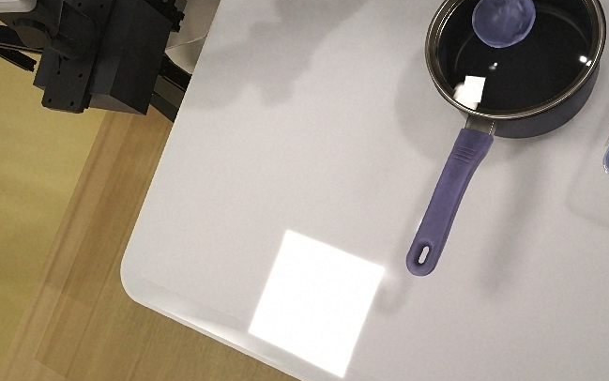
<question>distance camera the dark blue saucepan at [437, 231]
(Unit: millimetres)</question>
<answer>672 millimetres</answer>
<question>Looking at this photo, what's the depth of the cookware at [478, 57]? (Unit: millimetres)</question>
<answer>697 millimetres</answer>
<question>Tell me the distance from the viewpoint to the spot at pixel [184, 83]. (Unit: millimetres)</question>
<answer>1489 millimetres</answer>
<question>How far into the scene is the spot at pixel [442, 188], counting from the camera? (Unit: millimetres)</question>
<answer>682 millimetres</answer>
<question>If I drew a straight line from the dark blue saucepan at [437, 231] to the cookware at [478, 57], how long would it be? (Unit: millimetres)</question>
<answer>175 millimetres</answer>
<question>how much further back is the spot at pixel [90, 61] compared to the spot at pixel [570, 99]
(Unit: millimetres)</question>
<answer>262 millimetres</answer>
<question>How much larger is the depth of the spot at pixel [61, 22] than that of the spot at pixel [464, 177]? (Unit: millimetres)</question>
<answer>222 millimetres</answer>
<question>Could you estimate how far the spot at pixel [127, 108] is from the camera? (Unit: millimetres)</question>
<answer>988 millimetres</answer>
